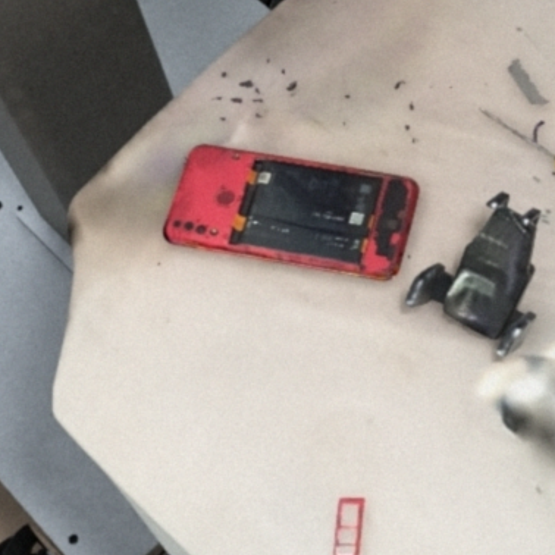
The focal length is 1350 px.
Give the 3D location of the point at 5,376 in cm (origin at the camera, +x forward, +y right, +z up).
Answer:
(135.0, -27.0, -9.8)

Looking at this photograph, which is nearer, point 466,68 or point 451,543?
point 451,543

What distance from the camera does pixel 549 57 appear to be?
959 millimetres

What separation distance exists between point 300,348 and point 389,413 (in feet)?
0.246

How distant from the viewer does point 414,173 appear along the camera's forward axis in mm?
932

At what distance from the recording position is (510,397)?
2.774 ft

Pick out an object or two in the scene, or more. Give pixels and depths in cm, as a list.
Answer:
- red phone (301, 198): 92.5 cm
- black phone holder (479, 292): 85.1 cm

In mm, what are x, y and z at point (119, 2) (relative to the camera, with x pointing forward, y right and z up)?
(1096, -126, 220)

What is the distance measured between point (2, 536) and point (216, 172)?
32.77 inches

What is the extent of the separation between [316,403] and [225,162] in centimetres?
19.2

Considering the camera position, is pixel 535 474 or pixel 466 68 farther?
pixel 466 68

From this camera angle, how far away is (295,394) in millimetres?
869

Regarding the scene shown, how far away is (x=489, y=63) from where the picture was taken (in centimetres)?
96.5

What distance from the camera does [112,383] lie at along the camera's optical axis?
2.929ft

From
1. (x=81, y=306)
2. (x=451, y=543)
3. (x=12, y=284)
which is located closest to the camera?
(x=451, y=543)

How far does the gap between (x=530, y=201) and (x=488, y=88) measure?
3.82 inches

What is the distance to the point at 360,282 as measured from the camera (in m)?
0.899

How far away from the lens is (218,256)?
92.5cm
